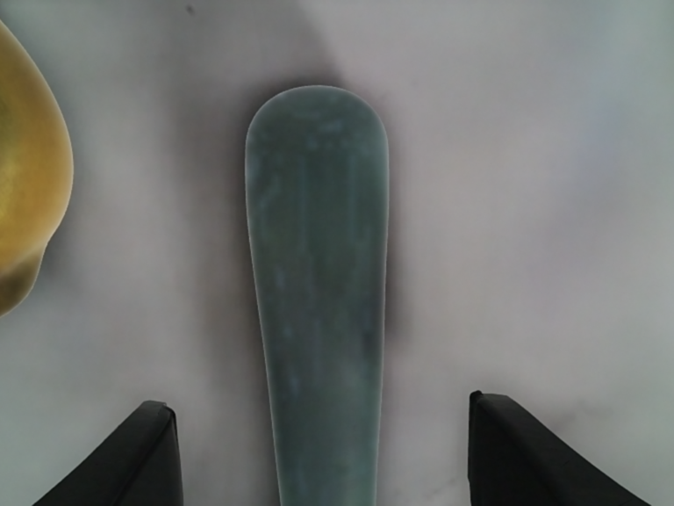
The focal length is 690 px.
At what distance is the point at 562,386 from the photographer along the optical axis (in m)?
0.138

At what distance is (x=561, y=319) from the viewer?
135 mm

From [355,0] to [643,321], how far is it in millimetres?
82

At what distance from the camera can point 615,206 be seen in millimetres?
129

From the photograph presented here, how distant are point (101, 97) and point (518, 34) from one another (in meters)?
0.077

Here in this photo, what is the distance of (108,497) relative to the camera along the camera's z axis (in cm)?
8.8

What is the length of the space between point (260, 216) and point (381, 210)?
20 millimetres

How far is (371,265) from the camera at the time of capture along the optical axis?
11.6cm

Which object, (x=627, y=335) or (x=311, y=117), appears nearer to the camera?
(x=311, y=117)

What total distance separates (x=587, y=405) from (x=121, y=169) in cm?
10.3

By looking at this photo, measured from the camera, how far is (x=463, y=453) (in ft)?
0.469

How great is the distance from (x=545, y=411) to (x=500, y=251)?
0.115 ft

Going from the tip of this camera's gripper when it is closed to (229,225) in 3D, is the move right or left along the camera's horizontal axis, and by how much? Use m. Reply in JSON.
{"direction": "left", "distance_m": 0.019}

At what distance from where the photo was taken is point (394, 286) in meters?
0.135

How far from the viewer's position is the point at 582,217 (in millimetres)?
130

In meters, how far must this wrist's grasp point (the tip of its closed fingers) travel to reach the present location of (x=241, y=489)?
0.035

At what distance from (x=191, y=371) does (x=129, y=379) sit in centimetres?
1.3

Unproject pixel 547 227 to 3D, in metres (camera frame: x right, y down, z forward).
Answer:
(0.040, -0.005, 0.131)

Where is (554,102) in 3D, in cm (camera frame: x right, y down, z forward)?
(3.9, -2.7, 12.5)

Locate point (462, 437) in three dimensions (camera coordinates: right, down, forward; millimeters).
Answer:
(26, 38, 142)

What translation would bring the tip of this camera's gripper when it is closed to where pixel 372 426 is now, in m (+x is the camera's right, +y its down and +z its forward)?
(0.008, -0.003, 0.002)

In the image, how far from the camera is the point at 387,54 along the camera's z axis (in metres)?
0.124

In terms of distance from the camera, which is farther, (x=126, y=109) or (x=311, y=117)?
(x=126, y=109)

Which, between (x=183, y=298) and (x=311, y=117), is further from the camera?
(x=183, y=298)

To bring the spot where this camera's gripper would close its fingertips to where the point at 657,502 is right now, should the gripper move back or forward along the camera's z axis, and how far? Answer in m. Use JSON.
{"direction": "forward", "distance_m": 0.021}
